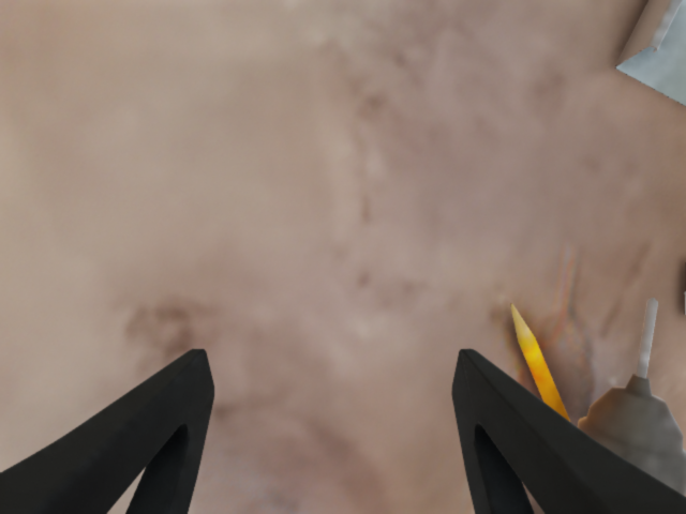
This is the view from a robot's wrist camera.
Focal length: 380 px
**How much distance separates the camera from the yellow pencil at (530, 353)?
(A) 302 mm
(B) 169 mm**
B

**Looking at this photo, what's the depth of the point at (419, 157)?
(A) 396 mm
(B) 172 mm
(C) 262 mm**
B

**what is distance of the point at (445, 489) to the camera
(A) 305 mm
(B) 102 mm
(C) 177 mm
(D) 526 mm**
C

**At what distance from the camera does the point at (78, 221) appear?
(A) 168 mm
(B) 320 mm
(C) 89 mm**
A

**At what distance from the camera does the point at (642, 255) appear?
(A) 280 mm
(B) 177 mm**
B

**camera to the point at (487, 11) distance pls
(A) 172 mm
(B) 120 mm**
A

